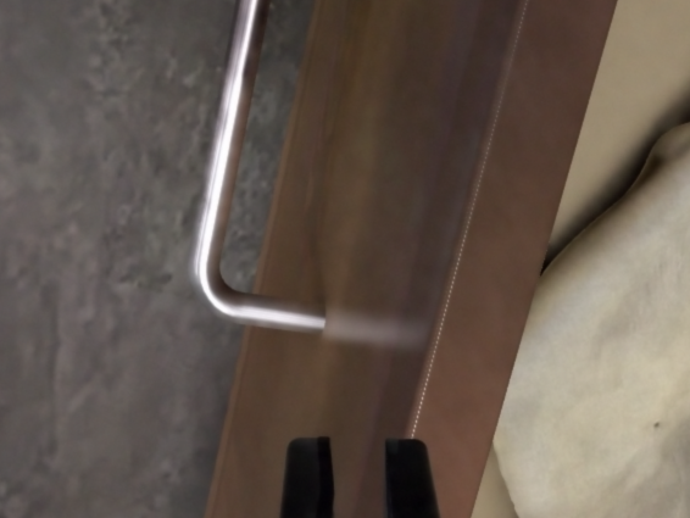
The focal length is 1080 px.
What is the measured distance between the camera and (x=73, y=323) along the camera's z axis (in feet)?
3.44

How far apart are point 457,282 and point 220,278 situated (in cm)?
8.6

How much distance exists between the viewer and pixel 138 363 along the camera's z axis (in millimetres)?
1076

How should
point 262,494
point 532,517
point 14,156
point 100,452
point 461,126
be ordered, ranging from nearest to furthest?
point 461,126, point 262,494, point 532,517, point 14,156, point 100,452

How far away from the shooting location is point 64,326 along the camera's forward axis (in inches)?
41.23

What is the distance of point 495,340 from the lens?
7.93 inches

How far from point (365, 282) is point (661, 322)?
12.4cm

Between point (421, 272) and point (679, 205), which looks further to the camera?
point (679, 205)

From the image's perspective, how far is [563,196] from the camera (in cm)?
33.3

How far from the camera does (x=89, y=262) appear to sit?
1.03m

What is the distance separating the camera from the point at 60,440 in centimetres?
108.4

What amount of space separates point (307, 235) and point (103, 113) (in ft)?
2.40

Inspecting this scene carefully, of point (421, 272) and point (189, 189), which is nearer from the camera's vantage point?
point (421, 272)

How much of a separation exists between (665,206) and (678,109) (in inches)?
1.51

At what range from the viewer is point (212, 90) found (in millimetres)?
1005

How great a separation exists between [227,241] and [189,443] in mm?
220

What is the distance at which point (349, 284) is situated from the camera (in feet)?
0.84

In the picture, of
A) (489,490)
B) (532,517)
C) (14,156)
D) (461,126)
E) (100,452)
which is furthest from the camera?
(100,452)

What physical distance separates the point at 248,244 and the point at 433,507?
0.92 metres

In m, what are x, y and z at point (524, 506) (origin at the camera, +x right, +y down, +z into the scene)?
(0.056, 0.077, 0.336)

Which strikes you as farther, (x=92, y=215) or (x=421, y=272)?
(x=92, y=215)

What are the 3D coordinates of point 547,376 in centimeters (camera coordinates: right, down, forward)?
(6.1, 3.5, 32.4)

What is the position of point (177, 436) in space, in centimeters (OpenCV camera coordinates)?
(-17.2, 18.3, 111.0)
